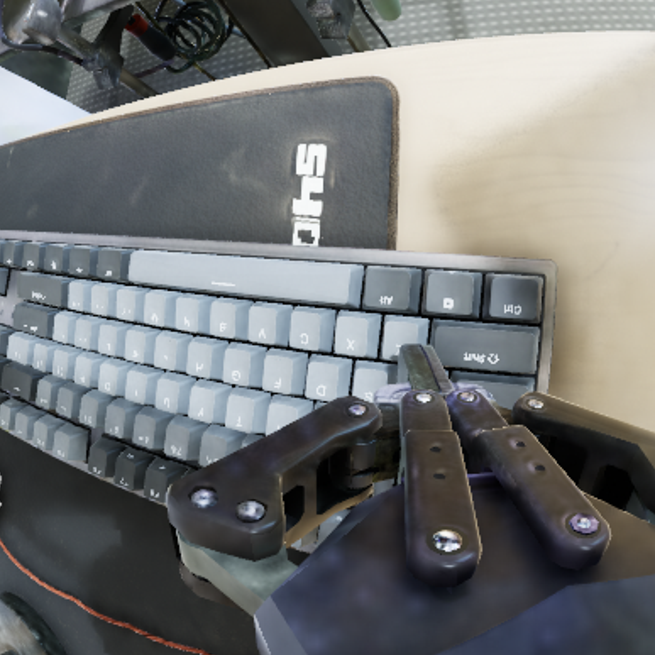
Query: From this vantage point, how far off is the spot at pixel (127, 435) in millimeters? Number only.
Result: 217
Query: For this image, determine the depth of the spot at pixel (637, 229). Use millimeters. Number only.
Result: 176
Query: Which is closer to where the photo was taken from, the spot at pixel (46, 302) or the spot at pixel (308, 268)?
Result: spot at pixel (308, 268)
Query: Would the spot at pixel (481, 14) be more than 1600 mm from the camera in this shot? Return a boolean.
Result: false
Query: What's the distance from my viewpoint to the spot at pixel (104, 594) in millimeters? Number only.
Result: 270
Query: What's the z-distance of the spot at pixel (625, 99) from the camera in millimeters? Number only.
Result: 175
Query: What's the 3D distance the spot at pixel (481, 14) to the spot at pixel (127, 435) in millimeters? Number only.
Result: 1132
